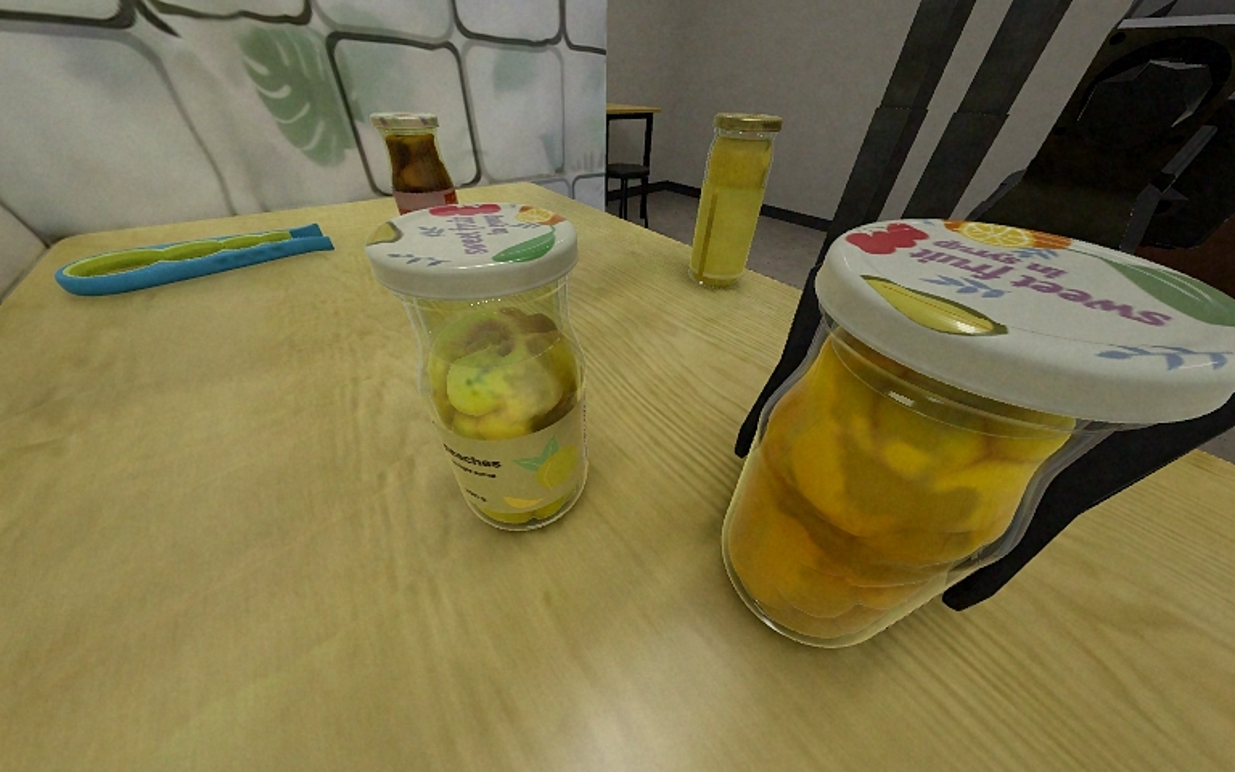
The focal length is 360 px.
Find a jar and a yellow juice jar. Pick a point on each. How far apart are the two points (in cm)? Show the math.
Jar: at (491, 430), depth ≈ 11.8 cm
Yellow juice jar: at (730, 198), depth ≈ 31.8 cm
Offset in the image plane ≈ 22.6 cm
Depth offset = 31.8 - 11.8 = 20.0 cm
Straight-line distance = √(offset in the image plane² + depth offset²) = √(22.6² + 20.0²) = 30.2 cm
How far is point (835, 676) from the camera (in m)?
0.13
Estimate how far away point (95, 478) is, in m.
0.18
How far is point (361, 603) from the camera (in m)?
0.14
